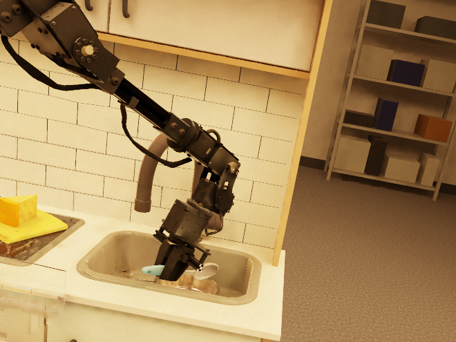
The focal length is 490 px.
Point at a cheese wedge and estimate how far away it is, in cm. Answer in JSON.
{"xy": [19, 209], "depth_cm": 70.1}
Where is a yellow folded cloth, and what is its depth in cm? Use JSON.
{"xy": [52, 226], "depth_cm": 73.9}
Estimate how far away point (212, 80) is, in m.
0.767
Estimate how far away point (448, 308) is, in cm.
232.8
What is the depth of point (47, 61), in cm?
77.2
